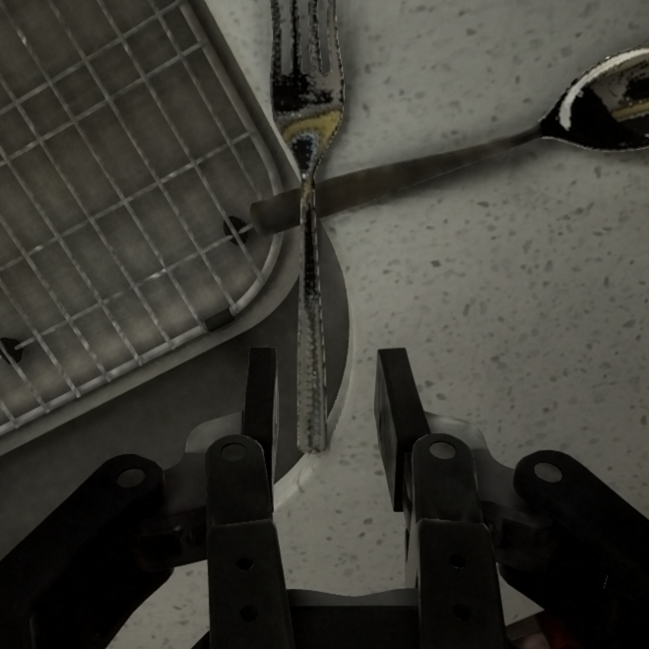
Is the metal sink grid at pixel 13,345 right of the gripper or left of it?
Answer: Hmm, left.
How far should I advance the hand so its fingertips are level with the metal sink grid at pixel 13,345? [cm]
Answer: Around 27.1 centimeters forward.
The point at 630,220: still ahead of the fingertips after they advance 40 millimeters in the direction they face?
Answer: Yes.
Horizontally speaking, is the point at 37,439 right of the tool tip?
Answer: No.
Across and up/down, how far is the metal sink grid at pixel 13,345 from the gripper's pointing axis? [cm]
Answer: It's 20.9 centimeters to the left and 16.2 centimeters down.
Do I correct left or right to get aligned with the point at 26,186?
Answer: I'd say left.
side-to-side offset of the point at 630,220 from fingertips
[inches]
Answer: About 4.4 inches to the right.
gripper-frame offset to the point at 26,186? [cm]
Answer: The hand-frame displacement from the fingertips to the point at 26,186 is 18.5 centimeters to the left, 4.9 centimeters down and 28.8 centimeters forward.
